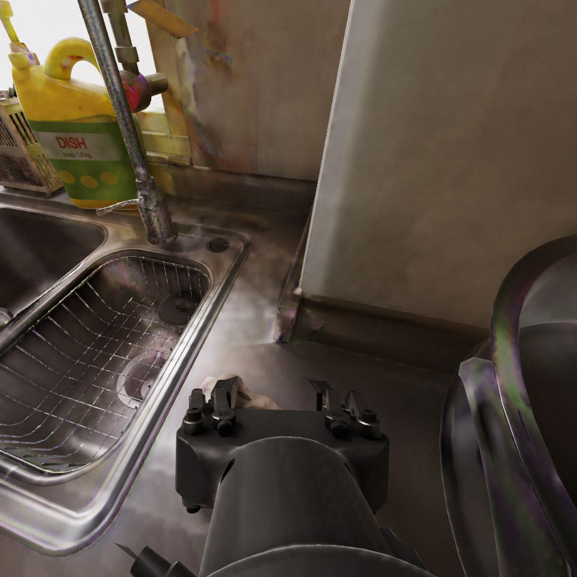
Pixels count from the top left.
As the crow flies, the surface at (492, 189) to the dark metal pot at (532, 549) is 18 cm.
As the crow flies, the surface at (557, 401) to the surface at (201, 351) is 27 cm.
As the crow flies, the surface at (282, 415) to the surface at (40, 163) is 65 cm.
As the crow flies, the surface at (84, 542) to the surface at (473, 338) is 34 cm.
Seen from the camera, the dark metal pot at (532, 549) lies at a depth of 7 cm.
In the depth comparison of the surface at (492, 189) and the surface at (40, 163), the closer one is the surface at (492, 189).
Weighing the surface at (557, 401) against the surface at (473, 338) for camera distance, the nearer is the surface at (557, 401).
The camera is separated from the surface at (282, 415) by 12 cm.
